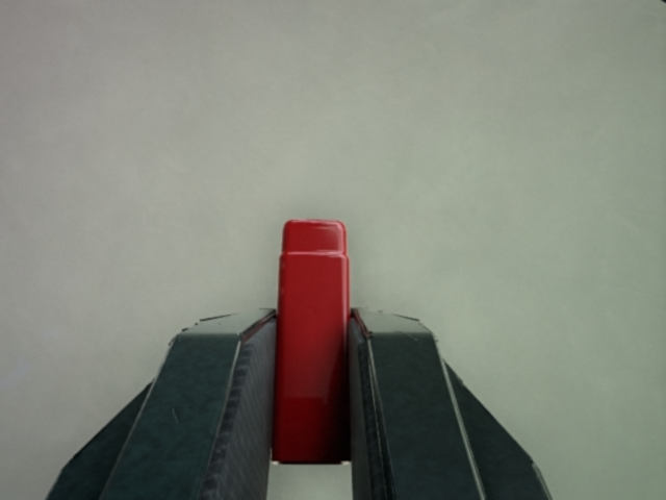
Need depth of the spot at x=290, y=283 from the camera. 8.9cm.
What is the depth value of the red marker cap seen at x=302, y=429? 8.2cm.
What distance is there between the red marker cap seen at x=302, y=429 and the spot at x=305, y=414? 0.2cm.
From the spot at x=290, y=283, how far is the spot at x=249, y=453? 3.1cm.
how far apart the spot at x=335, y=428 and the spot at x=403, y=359 2.6cm.
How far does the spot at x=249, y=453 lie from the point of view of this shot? 6.3cm.
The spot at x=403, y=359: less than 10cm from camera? Yes.
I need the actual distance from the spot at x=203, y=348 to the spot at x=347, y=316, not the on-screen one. 3.0cm.
